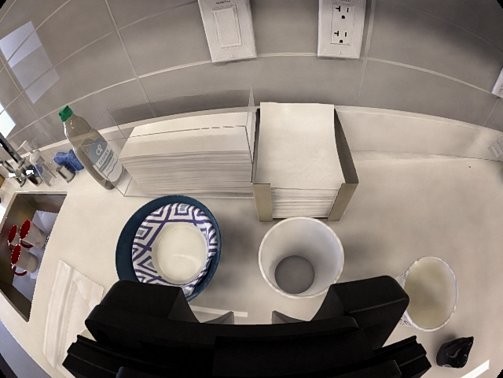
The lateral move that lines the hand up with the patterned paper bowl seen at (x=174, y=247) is 0.126 metres left.
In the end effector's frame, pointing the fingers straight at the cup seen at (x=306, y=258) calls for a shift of 0.084 metres right and 0.057 metres down.
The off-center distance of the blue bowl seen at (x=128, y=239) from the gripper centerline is 0.202 metres left.
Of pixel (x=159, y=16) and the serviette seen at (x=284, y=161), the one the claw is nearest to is the serviette seen at (x=284, y=161).
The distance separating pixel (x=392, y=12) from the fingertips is 0.414 metres.
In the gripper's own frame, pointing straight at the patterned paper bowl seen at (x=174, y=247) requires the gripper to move down.
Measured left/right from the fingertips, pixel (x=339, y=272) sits 0.087 metres right.
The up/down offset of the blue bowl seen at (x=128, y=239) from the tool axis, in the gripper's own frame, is 0.037 metres down.
